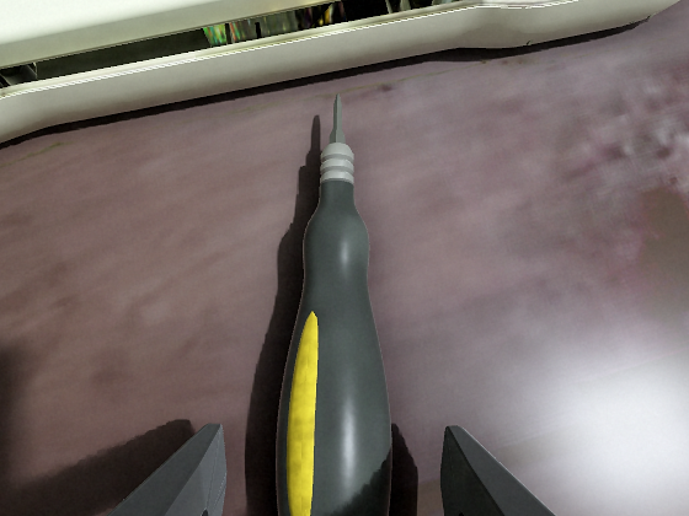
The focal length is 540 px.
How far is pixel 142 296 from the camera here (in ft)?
0.421

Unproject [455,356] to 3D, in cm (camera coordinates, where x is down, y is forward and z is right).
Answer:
(2.3, 12.6, 2.5)

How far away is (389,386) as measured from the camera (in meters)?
0.124

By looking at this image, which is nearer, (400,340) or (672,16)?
(400,340)

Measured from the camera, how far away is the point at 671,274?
0.432ft

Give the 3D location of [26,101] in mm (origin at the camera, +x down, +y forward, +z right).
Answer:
(-36, 121, -73)

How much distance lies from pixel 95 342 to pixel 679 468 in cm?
13.2

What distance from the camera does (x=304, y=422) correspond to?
0.100 meters

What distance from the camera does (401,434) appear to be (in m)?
0.121

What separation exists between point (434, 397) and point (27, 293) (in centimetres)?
9.9

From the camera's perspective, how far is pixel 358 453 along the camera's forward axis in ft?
0.324

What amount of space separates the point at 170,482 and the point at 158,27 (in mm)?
90

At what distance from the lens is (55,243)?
13.2cm

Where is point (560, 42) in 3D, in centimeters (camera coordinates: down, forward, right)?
(-5.9, 14.9, 5.9)

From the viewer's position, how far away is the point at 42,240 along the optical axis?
5.19 inches

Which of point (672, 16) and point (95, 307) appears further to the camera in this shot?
point (672, 16)

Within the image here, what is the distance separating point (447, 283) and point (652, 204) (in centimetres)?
5.6

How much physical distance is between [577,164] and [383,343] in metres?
0.068

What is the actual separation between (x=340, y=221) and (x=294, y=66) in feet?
0.147

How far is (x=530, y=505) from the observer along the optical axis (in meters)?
0.074

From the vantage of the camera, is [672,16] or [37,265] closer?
[37,265]
